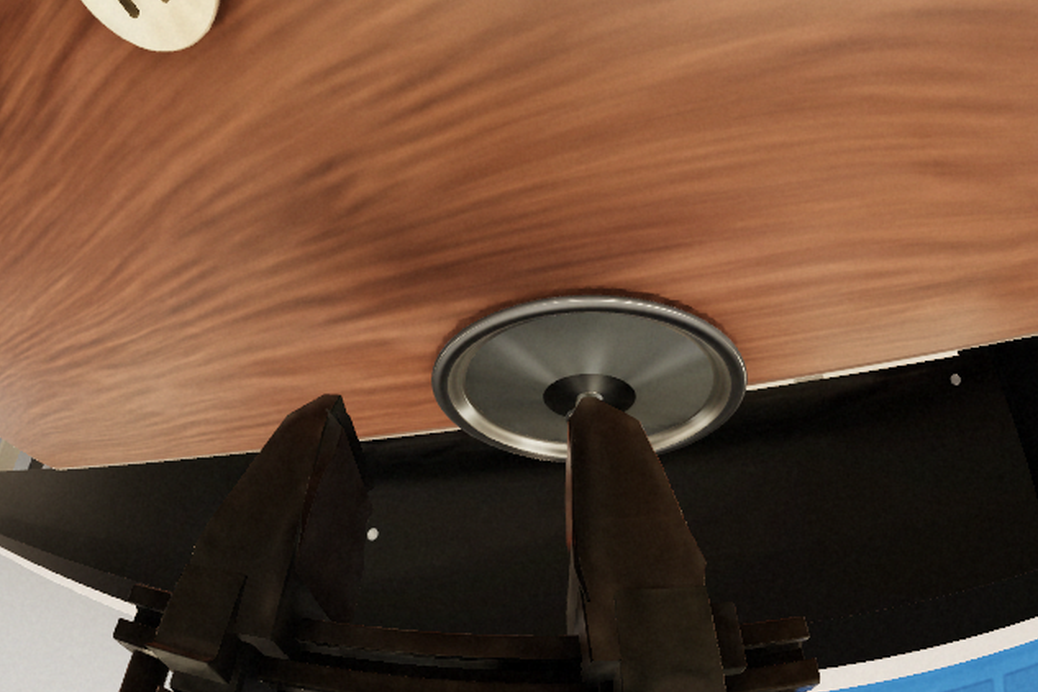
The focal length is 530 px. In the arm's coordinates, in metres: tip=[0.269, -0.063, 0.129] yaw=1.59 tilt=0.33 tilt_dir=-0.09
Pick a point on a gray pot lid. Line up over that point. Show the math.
Gray pot lid: at (519, 366)
Where the gripper would land: (490, 255)
Error right in the picture ≈ 0.005 m
Error up in the picture ≈ -0.043 m
Picture right, in the arm's axes = (cos(yaw), sin(yaw)) = (cos(1.59), sin(1.59)) = (-0.019, 1.000)
Picture up, in the arm's axes = (-sin(yaw), cos(yaw)) = (-1.000, -0.019)
Move = error right × picture right + error up × picture up = 0.005 × (-0.019, 1.000) + (-0.043) × (-1.000, -0.019) = (0.043, 0.006) m
Target = tip + move = (0.269, -0.063) + (0.043, 0.006) = (0.312, -0.057) m
Length of the move = √(0.043² + 0.006²) = 0.043 m
Lined up before the move (within 0.02 m)? 0.043 ≥ 0.02, so no
